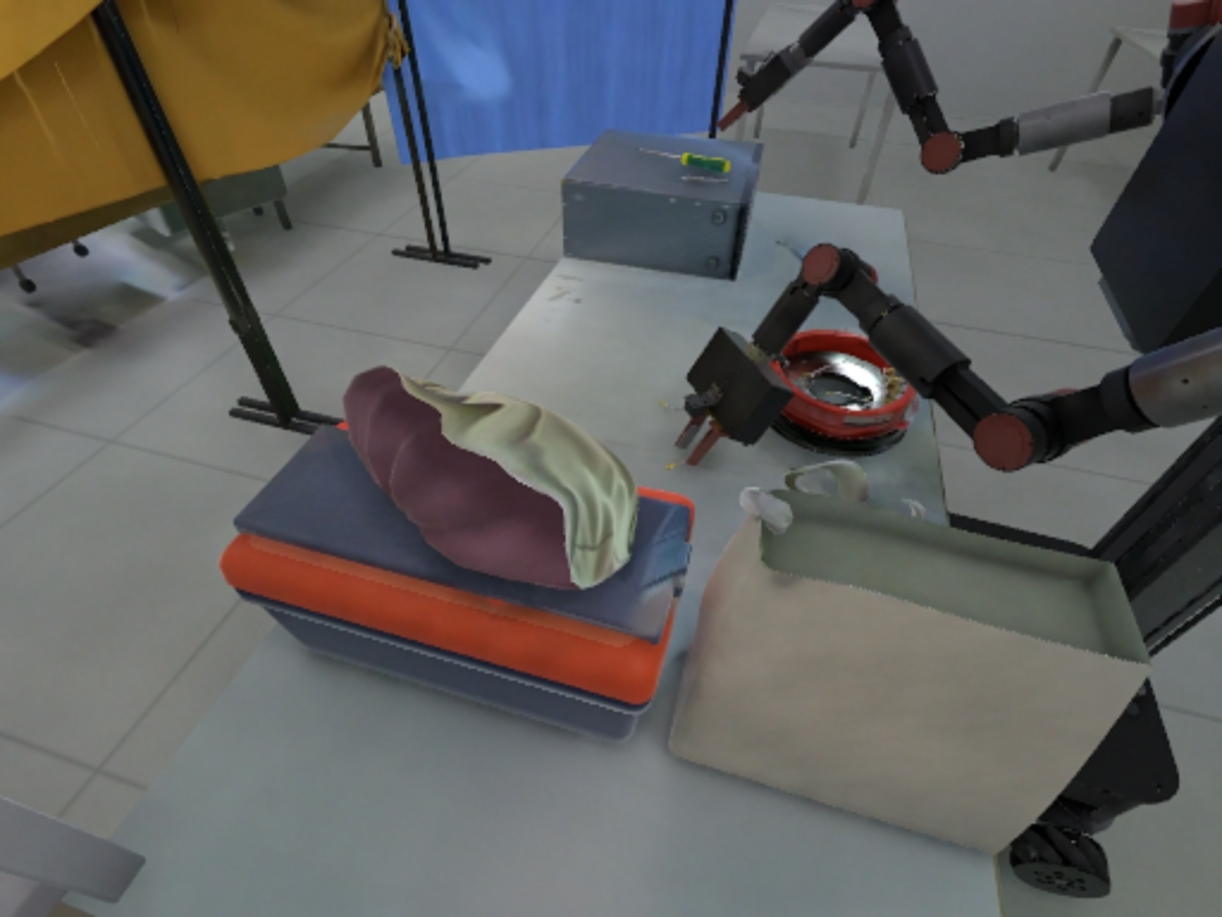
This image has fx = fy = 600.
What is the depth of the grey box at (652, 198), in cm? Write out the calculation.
Actual size ≈ 37.7 cm
Endpoints: (561, 185), (751, 212)
Size in pixels = sqrt((751 - 561)^2 + (212 - 185)^2) = 192 px
Depth = focal length * actual size / size in pixels = 600 * 37.7 / 192 = 117.8 cm
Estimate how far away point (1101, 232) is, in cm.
82.6
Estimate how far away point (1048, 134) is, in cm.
95.3
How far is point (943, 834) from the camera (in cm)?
52.7
